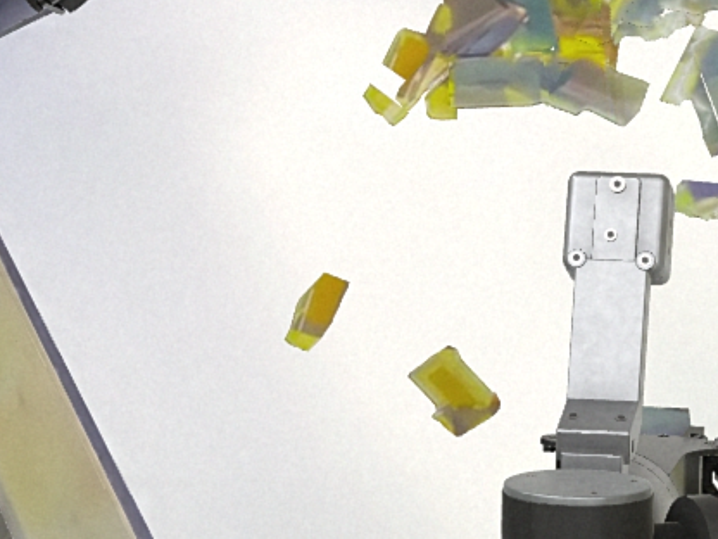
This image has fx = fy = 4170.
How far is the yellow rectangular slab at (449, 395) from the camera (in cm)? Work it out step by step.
Real span ~ 2.5 cm
Endpoints: (435, 408), (475, 373)
Span in the image = sqrt((475 - 435)**2 + (408 - 373)**2) = 53 px
Depth = focal length * real span / span in the image = 4170 * 2.5 / 53 = 196.7 cm
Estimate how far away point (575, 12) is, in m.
2.014
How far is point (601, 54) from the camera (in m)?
1.998
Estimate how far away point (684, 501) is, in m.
1.637
